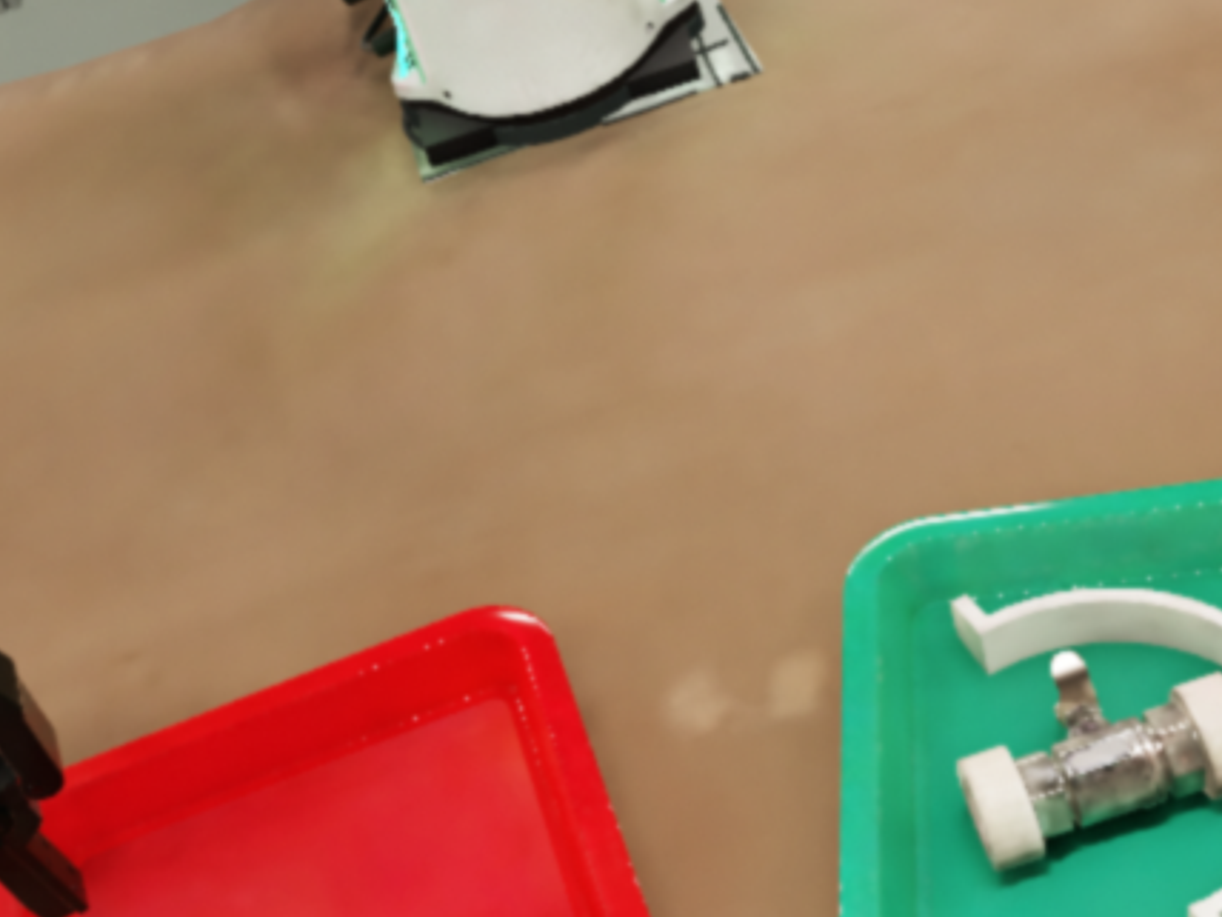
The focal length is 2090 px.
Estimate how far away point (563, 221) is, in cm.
115.5
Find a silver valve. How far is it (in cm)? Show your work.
Position in the image: (1015, 792)
Edge pixels: (1072, 651), (1125, 811)
Apparent span = √((1125 − 1072)² + (811 − 651)²) = 169 px
Physical span ≈ 6.3 cm
Distance = focal length × physical span / apparent span = 2090 × 6.3 / 169 = 77.9 cm
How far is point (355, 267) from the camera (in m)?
1.184
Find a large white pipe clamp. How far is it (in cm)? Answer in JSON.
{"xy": [1069, 618], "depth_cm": 83.4}
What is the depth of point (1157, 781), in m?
0.758
